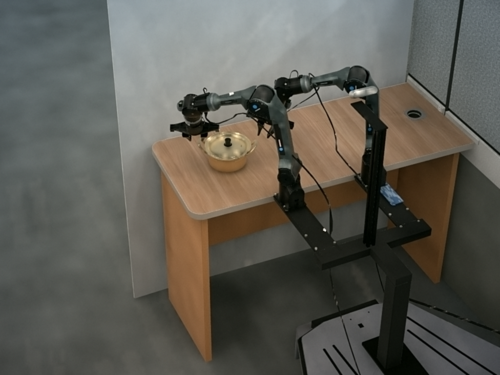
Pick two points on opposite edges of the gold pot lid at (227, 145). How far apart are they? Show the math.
True span ≈ 16.4 cm
Edges: (204, 145), (251, 145)
Span in the image = 251 − 204 = 47 px
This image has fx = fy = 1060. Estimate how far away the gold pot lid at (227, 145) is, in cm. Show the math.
Depth = focal length × true span ÷ span in the image = 1060 × 16.4 ÷ 47 = 369.9 cm
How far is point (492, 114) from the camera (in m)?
3.74
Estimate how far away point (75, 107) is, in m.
5.37
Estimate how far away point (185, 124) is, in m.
3.58
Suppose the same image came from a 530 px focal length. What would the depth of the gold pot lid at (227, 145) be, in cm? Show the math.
Depth = focal length × true span ÷ span in the image = 530 × 16.4 ÷ 47 = 184.9 cm
